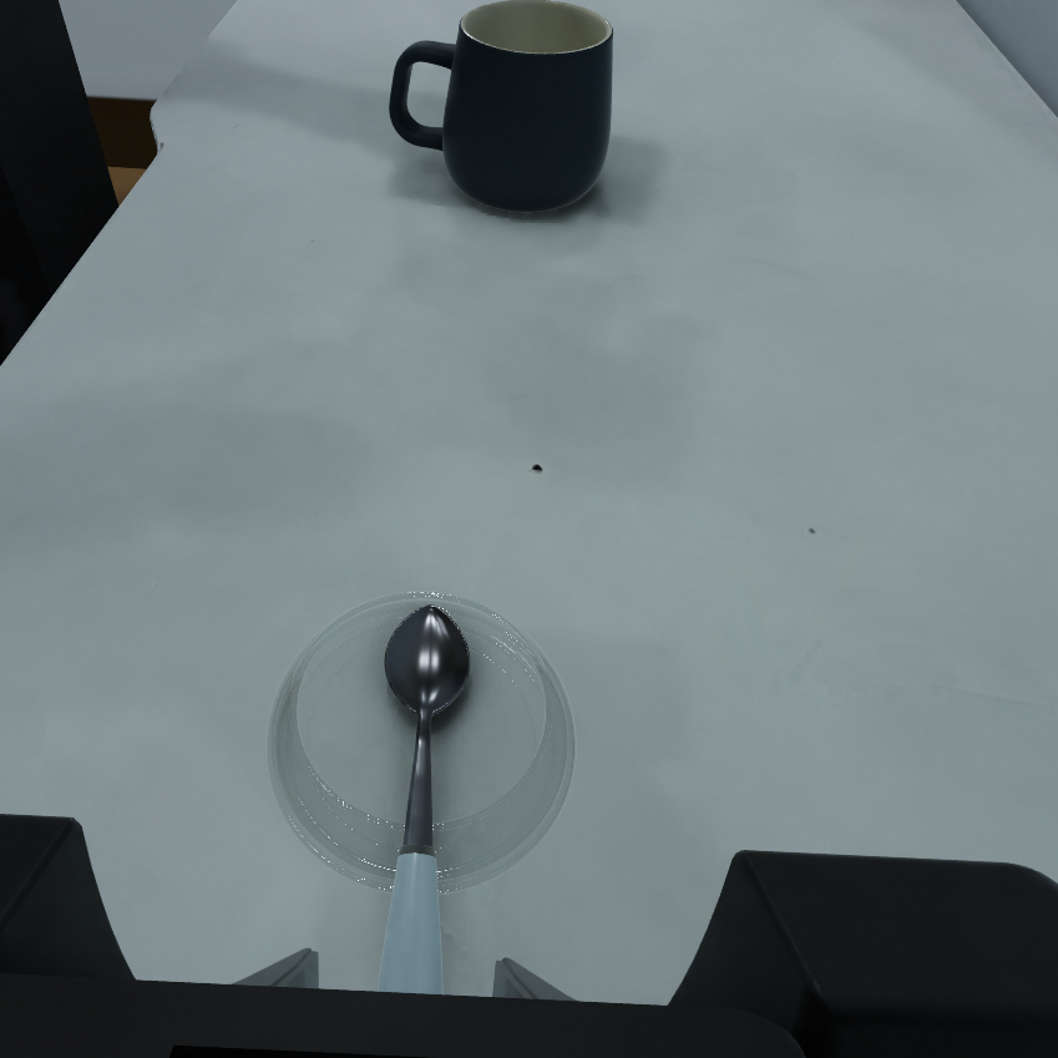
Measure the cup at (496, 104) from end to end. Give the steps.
Physical size ≈ 12.7 cm
Edge pixels: (389, 102), (611, 108)
Size in pixels = √((611 − 389)² + (108 − 102)²) = 222 px
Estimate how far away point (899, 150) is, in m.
0.53
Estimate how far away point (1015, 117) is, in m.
0.56
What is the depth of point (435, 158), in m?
0.51
